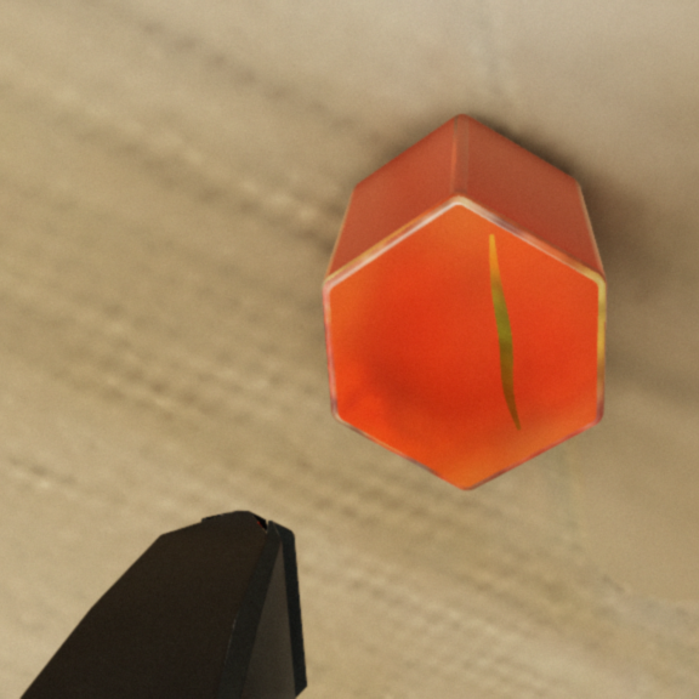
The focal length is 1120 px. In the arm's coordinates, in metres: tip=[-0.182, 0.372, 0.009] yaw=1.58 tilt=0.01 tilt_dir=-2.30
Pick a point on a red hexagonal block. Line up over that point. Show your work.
Red hexagonal block: at (495, 238)
Spot straight below the gripper: (527, 407)
Offset right in the picture ≈ -0.005 m
Offset up in the picture ≈ 0.024 m
Picture right, in the arm's axes = (cos(yaw), sin(yaw)) = (cos(1.58), sin(1.58)) = (-0.009, 1.000)
Picture up, in the arm's axes = (-sin(yaw), cos(yaw)) = (-1.000, -0.009)
Move = offset right * picture right + offset up * picture up = -0.005 * (-0.009, 1.000) + 0.024 * (-1.000, -0.009) = (-0.024, -0.005) m
Goal = tip + move = (-0.182, 0.372) + (-0.024, -0.005) = (-0.206, 0.367) m
Length of the move = sqrt((-0.024)^2 + (-0.005)^2) = 0.025 m
Already lined up (within 0.02 m)? 0.025 >= 0.02, so no
